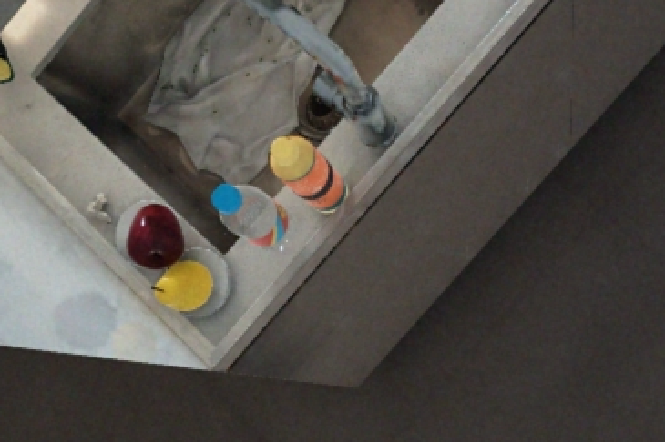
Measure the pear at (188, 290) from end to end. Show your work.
Real span ≈ 6.0 cm
Edge pixels: (167, 270), (202, 304)
Span in pixels = √((202 − 167)² + (304 − 270)²) = 49 px
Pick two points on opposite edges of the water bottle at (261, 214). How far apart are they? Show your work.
Real span ≈ 5.6 cm
Edge pixels: (247, 240), (271, 198)
Span in pixels = √((271 − 247)² + (240 − 198)²) = 48 px
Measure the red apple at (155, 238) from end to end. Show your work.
Real span ≈ 8.5 cm
Edge pixels: (155, 203), (155, 271)
Span in pixels = 271 − 203 = 68 px
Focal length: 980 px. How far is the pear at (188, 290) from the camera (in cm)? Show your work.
Distance from the camera = focal length × real span / span in pixels = 980 × 6.0 / 49 = 120.0 cm
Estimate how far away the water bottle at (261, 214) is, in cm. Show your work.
Distance from the camera = focal length × real span / span in pixels = 980 × 5.6 / 48 = 114.3 cm
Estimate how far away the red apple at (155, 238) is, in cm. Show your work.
Distance from the camera = focal length × real span / span in pixels = 980 × 8.5 / 68 = 122.5 cm
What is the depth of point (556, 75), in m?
1.463
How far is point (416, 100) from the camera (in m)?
1.216
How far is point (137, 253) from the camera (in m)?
1.216
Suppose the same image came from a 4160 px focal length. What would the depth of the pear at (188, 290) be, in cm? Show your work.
Distance from the camera = focal length × real span / span in pixels = 4160 × 6.0 / 49 = 509.4 cm
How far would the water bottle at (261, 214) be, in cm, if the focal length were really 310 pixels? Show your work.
Distance from the camera = focal length × real span / span in pixels = 310 × 5.6 / 48 = 36.2 cm
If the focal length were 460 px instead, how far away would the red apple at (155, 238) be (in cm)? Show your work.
Distance from the camera = focal length × real span / span in pixels = 460 × 8.5 / 68 = 57.5 cm
